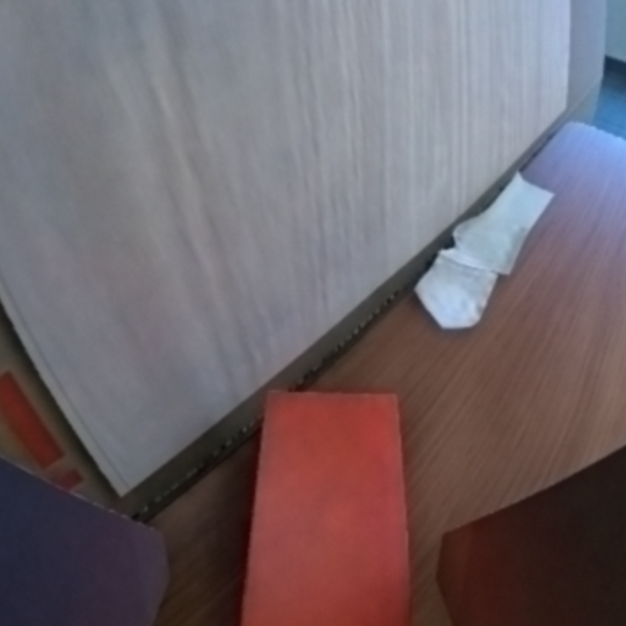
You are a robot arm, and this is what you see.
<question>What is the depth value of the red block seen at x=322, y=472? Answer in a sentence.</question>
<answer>The distance from the camera to the red block seen at x=322, y=472 comes out to 9.3 centimetres.</answer>
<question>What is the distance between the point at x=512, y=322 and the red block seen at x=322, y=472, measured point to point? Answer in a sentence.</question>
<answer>Taking depth into account, the point at x=512, y=322 and the red block seen at x=322, y=472 are 7.8 centimetres apart.</answer>
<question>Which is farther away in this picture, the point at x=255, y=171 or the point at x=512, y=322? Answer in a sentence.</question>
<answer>Depth comparison of the point at x=255, y=171 and the point at x=512, y=322: the farther is the point at x=512, y=322.</answer>
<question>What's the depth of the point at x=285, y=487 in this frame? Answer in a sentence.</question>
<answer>From where the picture was taken, the point at x=285, y=487 is about 9.0 centimetres away.</answer>
